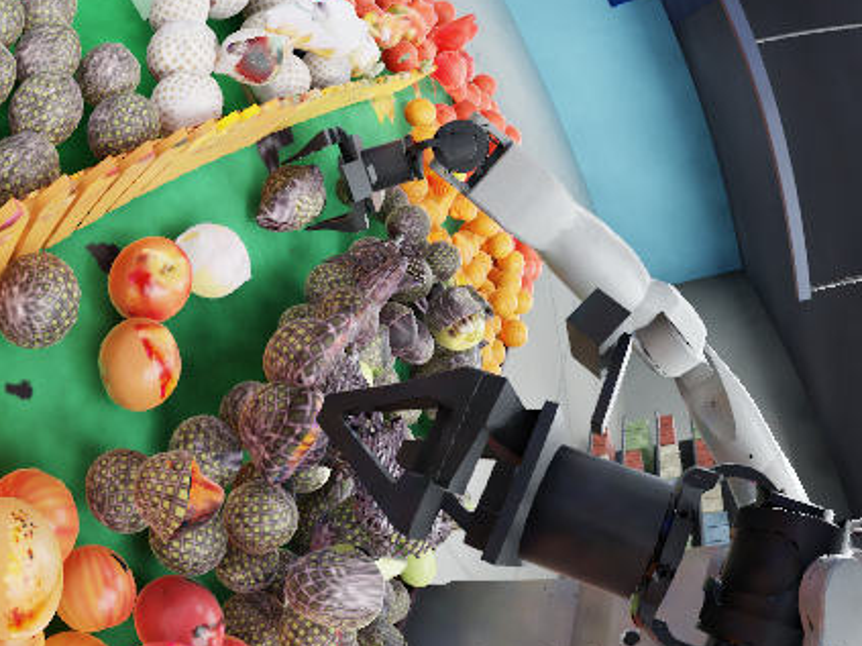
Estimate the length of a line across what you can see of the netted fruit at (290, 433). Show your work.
Actual size ≈ 8.5 cm
Edge pixels: (265, 383), (307, 468)
Size in pixels = sqrt((307 - 265)^2 + (468 - 383)^2) = 95 px
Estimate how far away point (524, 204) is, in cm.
55.4
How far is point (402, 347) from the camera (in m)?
0.654
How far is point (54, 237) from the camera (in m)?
0.304
